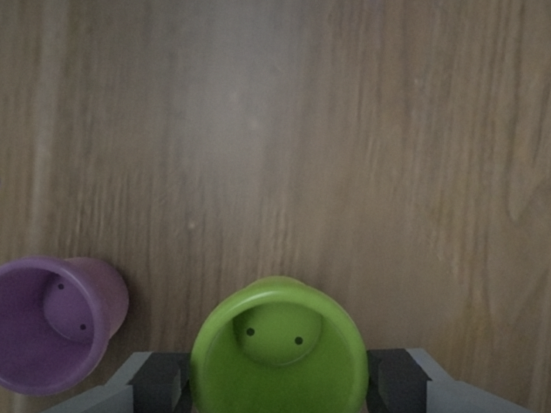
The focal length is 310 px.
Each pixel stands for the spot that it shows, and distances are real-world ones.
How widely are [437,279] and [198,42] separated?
0.570ft

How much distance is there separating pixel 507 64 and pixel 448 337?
14.3 cm

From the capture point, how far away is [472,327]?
0.163m

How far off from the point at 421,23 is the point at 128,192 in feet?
0.567

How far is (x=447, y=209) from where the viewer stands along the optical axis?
0.525 feet

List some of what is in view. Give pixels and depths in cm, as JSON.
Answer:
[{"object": "purple cup", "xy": [80, 313], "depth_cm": 16.3}]

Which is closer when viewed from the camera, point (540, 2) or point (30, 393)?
point (30, 393)

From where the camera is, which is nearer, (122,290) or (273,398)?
(273,398)

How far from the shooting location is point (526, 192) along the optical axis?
15.9cm

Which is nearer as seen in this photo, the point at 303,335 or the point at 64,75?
the point at 303,335

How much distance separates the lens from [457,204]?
160mm

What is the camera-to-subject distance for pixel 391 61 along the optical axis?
6.20 inches

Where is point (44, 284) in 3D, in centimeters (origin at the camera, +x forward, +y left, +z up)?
(16.3, 12.0, -4.1)

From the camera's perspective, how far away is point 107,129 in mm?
162

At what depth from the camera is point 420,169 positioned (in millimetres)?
159

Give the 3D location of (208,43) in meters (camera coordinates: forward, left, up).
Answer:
(0.159, 0.034, 0.083)

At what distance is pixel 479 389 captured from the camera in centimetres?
6.3

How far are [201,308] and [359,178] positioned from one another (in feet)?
0.353
